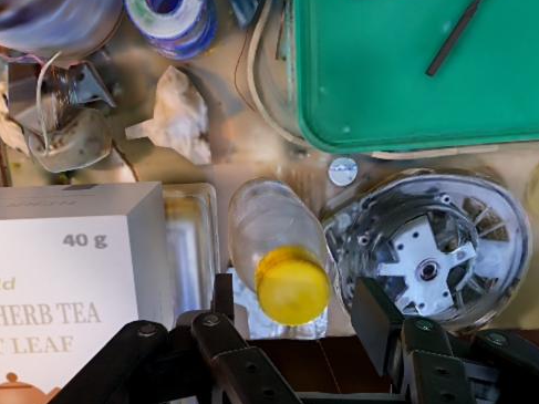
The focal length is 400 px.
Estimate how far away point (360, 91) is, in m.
0.232
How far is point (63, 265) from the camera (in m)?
0.145
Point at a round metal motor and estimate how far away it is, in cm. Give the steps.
Position in the image: (433, 270)
Edges: (365, 217), (468, 280)
Apparent size = sqrt((468 - 365)^2 + (280 - 217)^2) = 121 px
True size ≈ 9.0 cm
Depth = focal length * true size / apparent size = 400 * 9.0 / 121 = 29.8 cm
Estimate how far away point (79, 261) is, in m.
0.145
